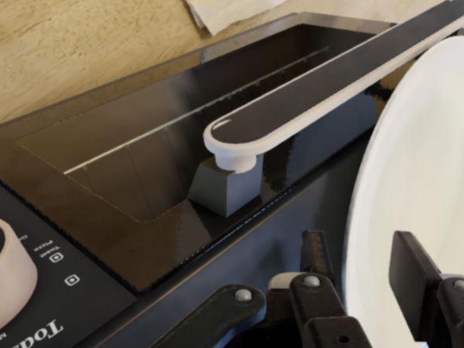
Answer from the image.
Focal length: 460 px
1. How much left-right adjustment before the fingers are lined up with the surface at <72, 88>? (Unit: cm) Answer in a sentence.
I need to move sideways to line up with the surface at <72, 88>, and the move is 16.7cm to the left.
2. From this vantage point, how far off is the surface at <72, 88>? (Unit: cm) Answer in a sentence.
The depth of the surface at <72, 88> is 30.6cm.
3. whats the distance to the surface at <345, 8> from the gripper fingers
(Unit: cm) Answer in a sentence.
The separation between the fingertips and the surface at <345, 8> measures 39.8cm.
4. Say whether I should move up or down, in my camera's view, to point at the surface at <72, 88>. Answer in a sentence.
Per the wrist feed, pointing the jaws at the surface at <72, 88> needs a move up.
